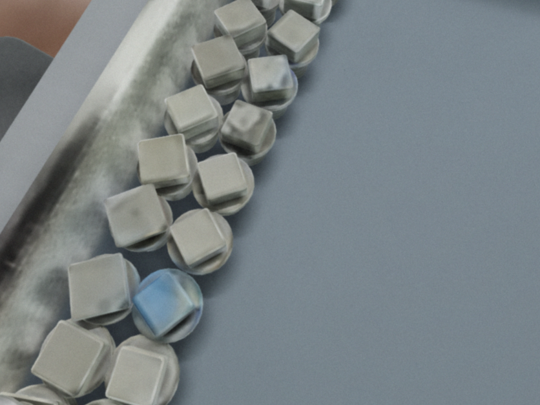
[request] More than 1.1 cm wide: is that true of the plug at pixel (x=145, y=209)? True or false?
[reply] true
